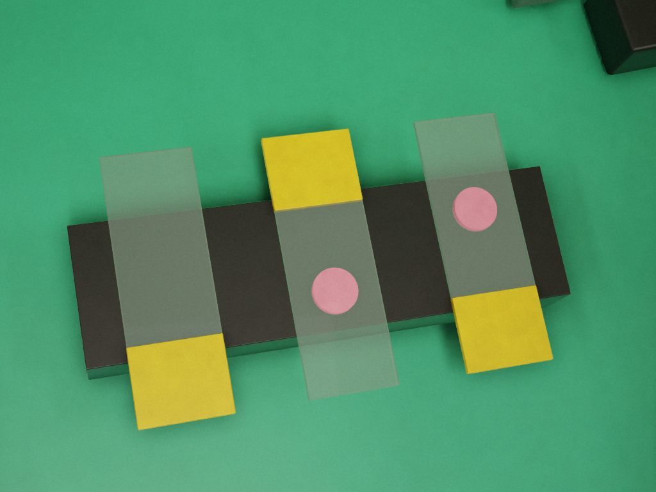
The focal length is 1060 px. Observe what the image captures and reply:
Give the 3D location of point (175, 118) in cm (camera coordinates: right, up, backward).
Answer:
(-4.6, 3.9, -32.5)

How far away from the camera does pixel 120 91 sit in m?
0.32

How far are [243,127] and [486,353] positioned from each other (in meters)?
0.10

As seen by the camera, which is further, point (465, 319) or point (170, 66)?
point (170, 66)

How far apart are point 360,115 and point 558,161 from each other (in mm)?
67

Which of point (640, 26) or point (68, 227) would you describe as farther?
point (640, 26)

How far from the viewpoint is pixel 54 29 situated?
32.5 cm

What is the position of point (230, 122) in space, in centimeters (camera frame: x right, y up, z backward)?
(-3.0, 3.8, -32.8)

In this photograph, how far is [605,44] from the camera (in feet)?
1.16

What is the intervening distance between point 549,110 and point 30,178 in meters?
0.17

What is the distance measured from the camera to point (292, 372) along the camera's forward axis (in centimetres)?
31.2

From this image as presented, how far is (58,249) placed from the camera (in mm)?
308

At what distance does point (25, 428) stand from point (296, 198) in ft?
0.32

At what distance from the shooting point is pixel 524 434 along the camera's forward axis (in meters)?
0.32

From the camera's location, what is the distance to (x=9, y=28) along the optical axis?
0.32m

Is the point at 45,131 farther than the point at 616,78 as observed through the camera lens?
No

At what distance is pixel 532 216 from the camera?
316 mm
